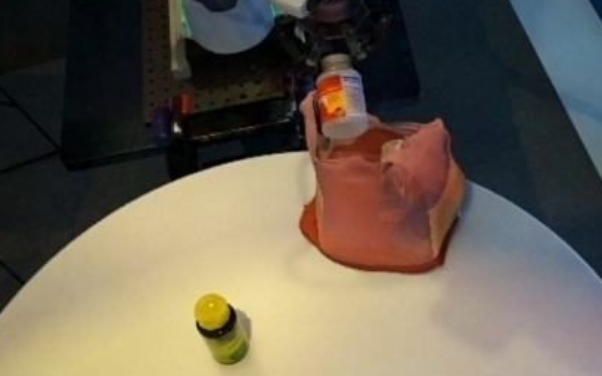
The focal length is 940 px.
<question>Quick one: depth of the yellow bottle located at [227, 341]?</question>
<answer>Roughly 3.8 feet</answer>
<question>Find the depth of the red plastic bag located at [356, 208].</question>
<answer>Roughly 3.9 feet</answer>
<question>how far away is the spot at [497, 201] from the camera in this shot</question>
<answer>Roughly 4.2 feet</answer>
